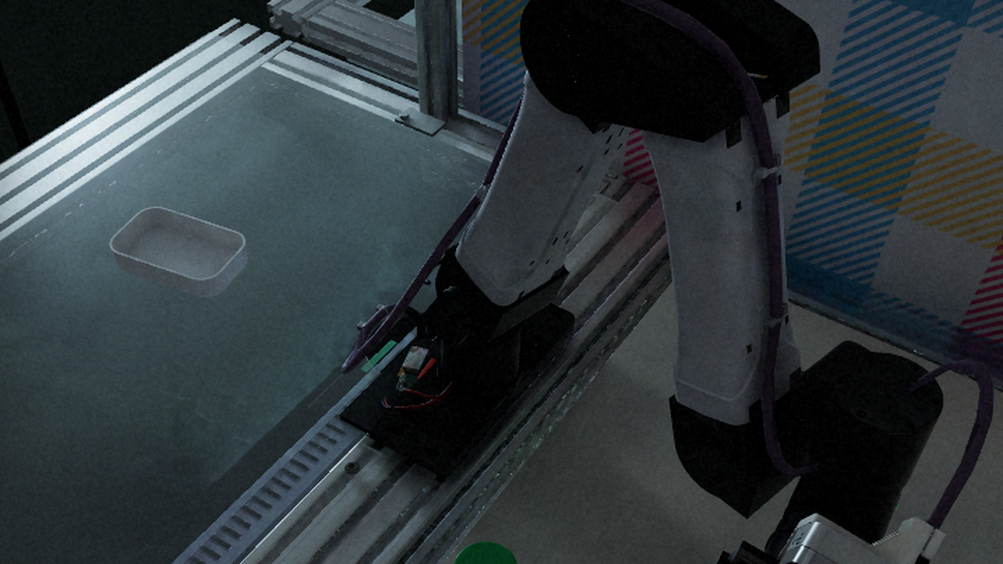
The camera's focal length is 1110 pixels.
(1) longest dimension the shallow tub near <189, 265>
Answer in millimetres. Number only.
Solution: 116
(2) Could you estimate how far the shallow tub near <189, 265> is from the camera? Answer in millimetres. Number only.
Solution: 998
